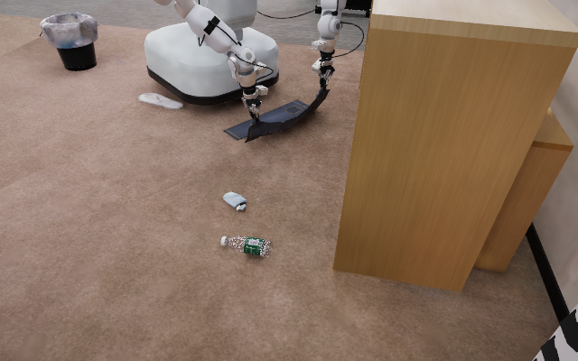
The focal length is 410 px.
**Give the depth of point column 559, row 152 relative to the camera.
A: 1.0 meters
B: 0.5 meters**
A

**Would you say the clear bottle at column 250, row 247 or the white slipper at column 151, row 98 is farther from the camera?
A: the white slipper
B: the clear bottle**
A

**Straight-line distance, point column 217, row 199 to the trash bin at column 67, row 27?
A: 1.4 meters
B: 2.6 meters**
A

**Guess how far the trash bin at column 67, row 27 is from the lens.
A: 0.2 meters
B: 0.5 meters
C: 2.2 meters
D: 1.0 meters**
C

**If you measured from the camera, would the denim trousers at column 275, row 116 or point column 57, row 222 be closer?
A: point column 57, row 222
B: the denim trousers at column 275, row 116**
A

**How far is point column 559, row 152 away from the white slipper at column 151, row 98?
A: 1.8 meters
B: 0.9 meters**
A

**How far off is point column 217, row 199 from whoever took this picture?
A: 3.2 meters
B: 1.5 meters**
B

